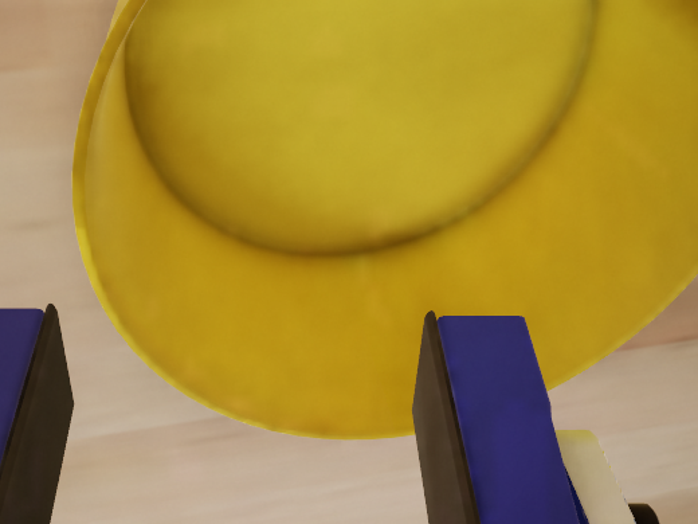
- In this wrist-cam shot, is pixel (x=559, y=316) on the left or the right side of the fingers?
- right
- Left/right offset of pixel (x=353, y=2) with respect to the end effector?
- right 2.0 centimetres
- Robot self-check: advance 20 centimetres in gripper direction; still short of pixel (x=353, y=2)?
- no
- Estimate how much forward motion is left before the fingertips draw even with pixel (x=263, y=113).
- 8.2 centimetres
- How far past the fingertips, in the pointing direction, is pixel (x=559, y=316)?
- 5.8 centimetres
